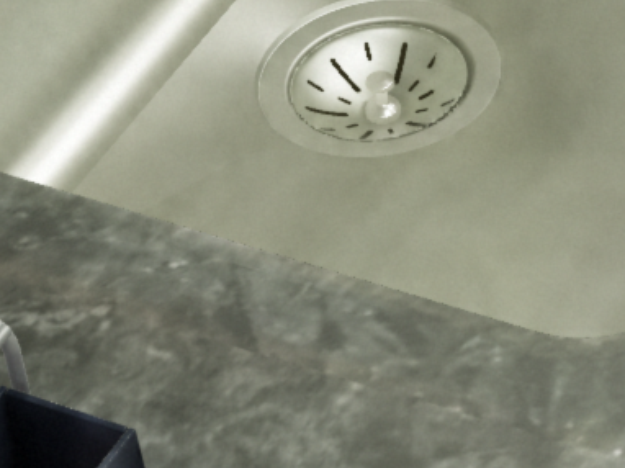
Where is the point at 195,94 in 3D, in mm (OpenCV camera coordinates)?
(-55, -66, 1677)

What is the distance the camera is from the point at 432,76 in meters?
1.70

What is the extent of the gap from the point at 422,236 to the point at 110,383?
11.39 inches

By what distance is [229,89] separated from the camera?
1681 millimetres

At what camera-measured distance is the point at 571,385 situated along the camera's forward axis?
129.9 cm

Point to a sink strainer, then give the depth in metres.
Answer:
[364, 71], 1.709 metres

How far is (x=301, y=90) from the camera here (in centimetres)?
169.2

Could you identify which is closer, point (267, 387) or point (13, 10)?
point (267, 387)

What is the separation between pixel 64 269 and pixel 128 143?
0.28 meters

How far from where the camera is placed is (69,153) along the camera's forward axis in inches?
64.89

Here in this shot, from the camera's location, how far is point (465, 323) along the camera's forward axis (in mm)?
1330

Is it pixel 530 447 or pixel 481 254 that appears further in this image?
pixel 481 254

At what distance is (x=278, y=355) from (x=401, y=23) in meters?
0.41

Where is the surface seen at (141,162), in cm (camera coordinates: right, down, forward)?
(-7.9, -3.3, 164.5)

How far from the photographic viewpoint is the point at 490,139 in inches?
64.25

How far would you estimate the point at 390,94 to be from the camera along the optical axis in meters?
1.70

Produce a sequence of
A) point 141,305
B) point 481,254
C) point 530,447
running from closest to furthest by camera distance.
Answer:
point 530,447 < point 141,305 < point 481,254

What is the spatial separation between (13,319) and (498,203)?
12.11 inches
